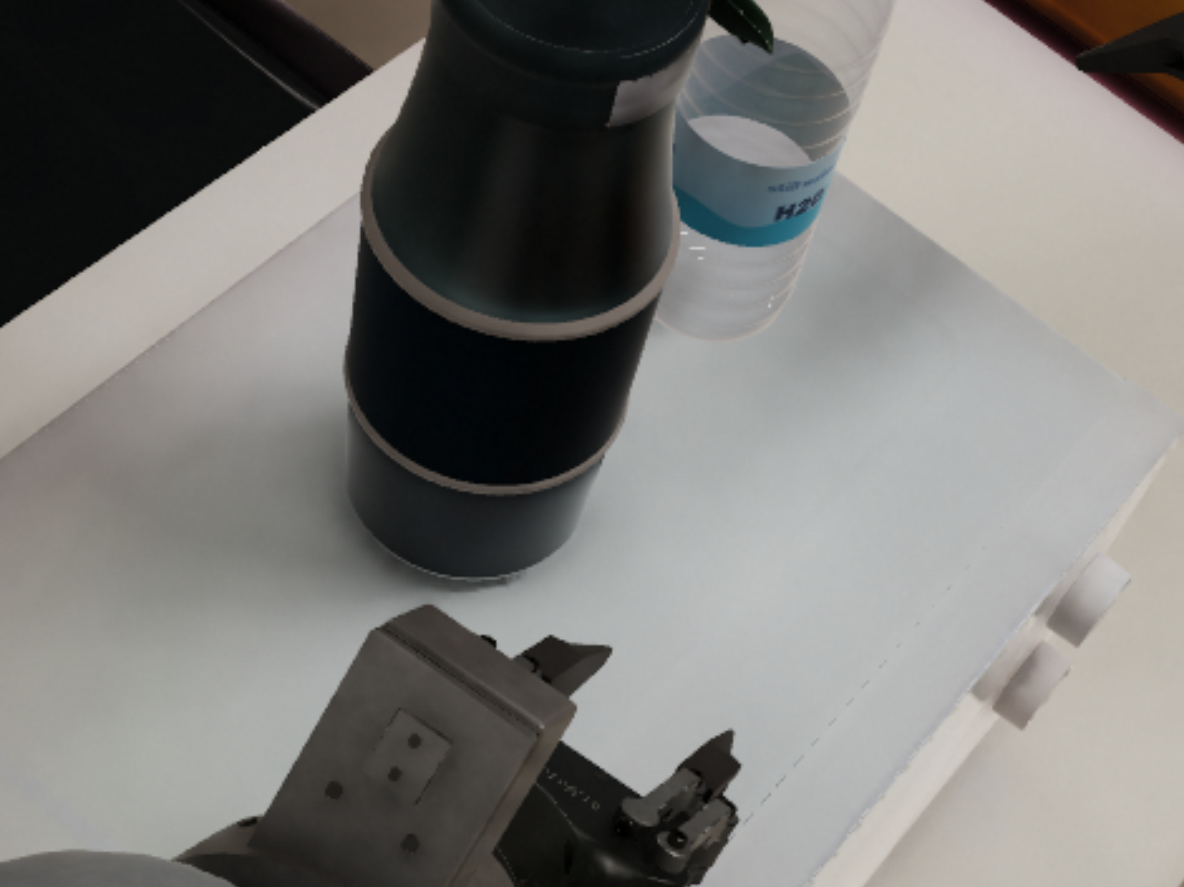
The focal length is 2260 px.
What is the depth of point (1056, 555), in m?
0.854
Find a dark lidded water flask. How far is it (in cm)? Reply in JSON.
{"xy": [454, 437], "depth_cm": 70.0}
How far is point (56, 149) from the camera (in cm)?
140.9
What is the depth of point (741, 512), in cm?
82.7
